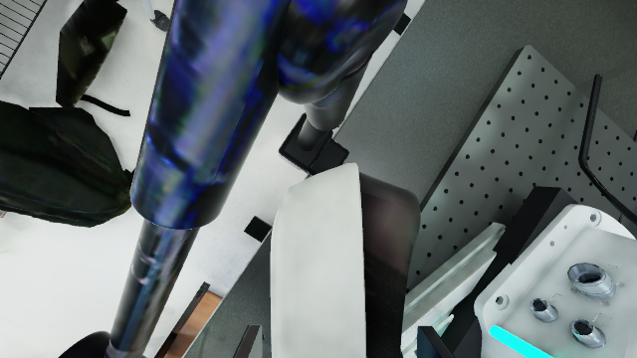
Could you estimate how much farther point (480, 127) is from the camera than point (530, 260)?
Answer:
About 6.2 centimetres
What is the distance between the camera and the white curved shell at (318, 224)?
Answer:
About 14.2 centimetres
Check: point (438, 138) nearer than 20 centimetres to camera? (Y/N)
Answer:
N
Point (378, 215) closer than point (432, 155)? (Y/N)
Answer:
Y
